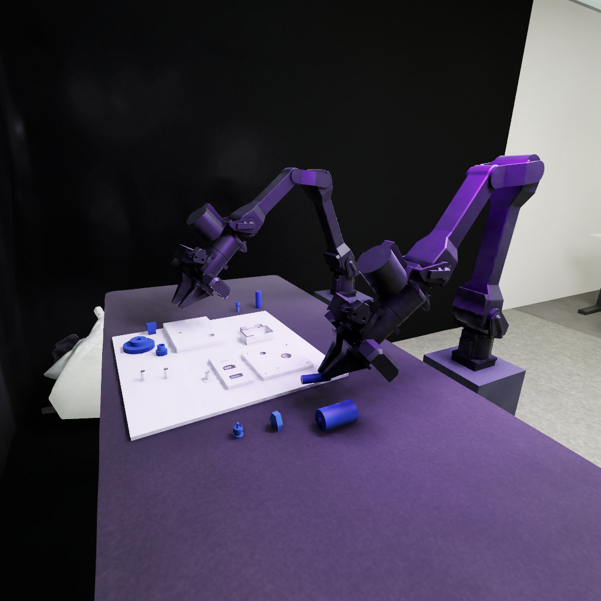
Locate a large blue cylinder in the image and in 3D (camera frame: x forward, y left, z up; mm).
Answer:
[322,415], at (532, -32, -170)

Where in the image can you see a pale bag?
(52,373)

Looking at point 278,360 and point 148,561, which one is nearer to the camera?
point 148,561

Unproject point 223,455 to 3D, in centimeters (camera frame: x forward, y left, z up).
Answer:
(49.2, 10.5, -21.0)

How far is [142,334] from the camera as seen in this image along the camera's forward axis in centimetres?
84.3

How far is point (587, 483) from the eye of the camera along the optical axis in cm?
45.8

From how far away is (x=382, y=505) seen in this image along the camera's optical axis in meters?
0.421

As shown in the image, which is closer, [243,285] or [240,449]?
[240,449]

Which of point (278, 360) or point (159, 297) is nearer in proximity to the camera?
point (278, 360)

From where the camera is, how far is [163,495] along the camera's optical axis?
1.406 ft

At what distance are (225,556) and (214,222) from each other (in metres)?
0.636

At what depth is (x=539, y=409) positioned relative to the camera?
194.9cm

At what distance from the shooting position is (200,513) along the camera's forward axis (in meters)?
0.406

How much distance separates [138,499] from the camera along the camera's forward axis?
422 mm

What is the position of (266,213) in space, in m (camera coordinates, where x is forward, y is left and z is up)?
(0.898, 0.085, 0.215)

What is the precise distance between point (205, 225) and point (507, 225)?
60.5 centimetres

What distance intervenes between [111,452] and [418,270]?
0.508 m

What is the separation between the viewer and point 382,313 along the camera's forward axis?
22.38 inches

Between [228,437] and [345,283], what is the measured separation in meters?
0.711

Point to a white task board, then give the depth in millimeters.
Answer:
(199, 351), 767 millimeters
